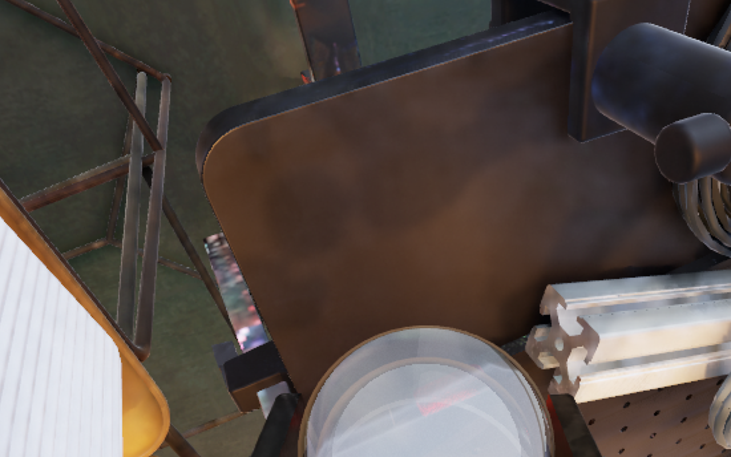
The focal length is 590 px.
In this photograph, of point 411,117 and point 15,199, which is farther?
point 15,199

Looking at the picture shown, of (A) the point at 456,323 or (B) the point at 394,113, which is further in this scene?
(A) the point at 456,323

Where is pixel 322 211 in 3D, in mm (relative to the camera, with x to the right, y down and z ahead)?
(-14, -5, 217)

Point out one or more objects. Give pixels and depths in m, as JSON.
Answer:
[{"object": "clear tumbler", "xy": [459, 440], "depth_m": 0.126}]

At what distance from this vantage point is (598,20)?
204 millimetres

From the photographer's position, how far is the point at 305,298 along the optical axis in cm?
23.2

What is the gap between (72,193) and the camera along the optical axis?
695 mm

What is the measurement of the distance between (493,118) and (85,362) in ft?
0.64

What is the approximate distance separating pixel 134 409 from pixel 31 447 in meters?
0.15

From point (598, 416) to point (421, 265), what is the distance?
17.7cm

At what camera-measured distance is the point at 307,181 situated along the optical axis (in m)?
0.21

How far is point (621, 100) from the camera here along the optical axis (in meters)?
0.20

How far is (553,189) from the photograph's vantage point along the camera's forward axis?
24.6 cm

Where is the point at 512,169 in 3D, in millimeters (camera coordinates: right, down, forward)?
(59, -23, 234)

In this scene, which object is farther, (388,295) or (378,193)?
(388,295)

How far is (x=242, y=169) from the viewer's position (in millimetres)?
200

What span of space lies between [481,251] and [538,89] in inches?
2.72

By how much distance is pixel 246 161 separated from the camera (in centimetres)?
19.9
